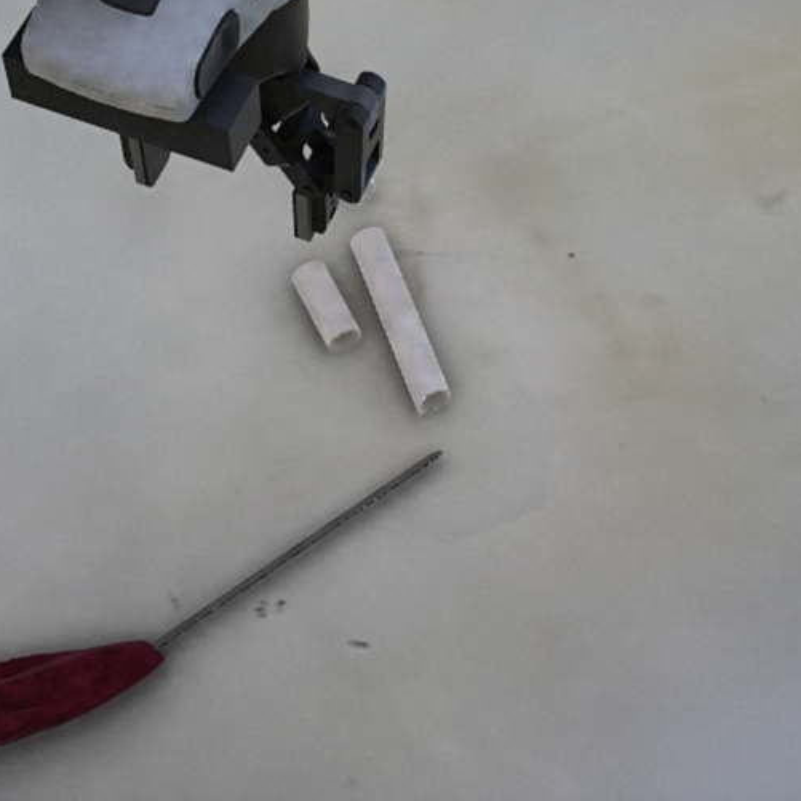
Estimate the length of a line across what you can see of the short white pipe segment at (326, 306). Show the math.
True size ≈ 5.2 cm
Edges: (303, 263), (348, 348)
Apparent size = sqrt((348 - 303)^2 + (348 - 263)^2) = 96 px
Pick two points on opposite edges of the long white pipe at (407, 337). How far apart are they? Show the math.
True size ≈ 10.9 cm
Edges: (364, 228), (436, 408)
Apparent size = sqrt((436 - 364)^2 + (408 - 228)^2) = 194 px
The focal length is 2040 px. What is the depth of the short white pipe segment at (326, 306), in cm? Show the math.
Distance = focal length * true size / apparent size = 2040 * 5.2 / 96 = 110.5 cm
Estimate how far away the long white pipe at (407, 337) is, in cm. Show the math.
Distance = focal length * true size / apparent size = 2040 * 10.9 / 194 = 114.6 cm
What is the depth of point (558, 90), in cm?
119.1
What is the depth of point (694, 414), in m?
1.063
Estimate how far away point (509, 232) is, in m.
1.130
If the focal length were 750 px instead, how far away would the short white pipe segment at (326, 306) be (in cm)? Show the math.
Distance = focal length * true size / apparent size = 750 * 5.2 / 96 = 40.6 cm
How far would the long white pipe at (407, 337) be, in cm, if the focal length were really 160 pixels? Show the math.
Distance = focal length * true size / apparent size = 160 * 10.9 / 194 = 9.0 cm
